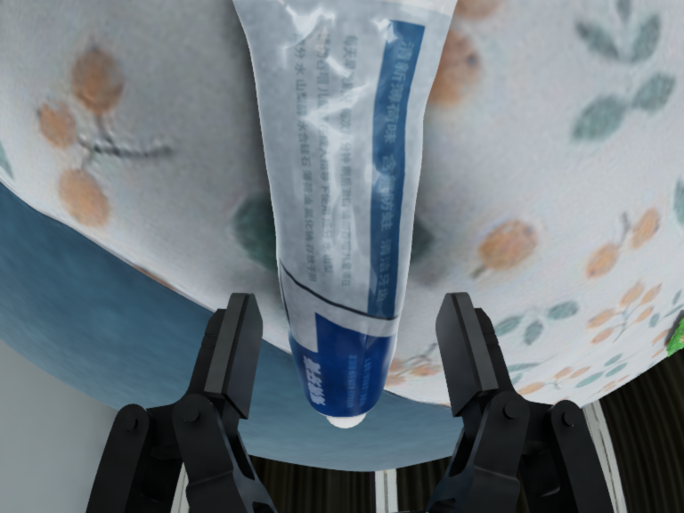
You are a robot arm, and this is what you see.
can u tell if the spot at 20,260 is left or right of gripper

Looks like left.

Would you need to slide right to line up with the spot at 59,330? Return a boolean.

False

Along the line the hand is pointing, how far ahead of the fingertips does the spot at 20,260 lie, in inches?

About 0.7 in, forward only.

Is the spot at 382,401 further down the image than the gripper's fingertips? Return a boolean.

True.

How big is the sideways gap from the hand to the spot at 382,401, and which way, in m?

0.027 m right to line up with the spot at 382,401.

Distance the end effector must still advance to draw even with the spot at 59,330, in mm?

Still 18 mm.

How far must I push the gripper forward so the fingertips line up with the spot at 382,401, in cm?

About 1.7 cm, forward only.

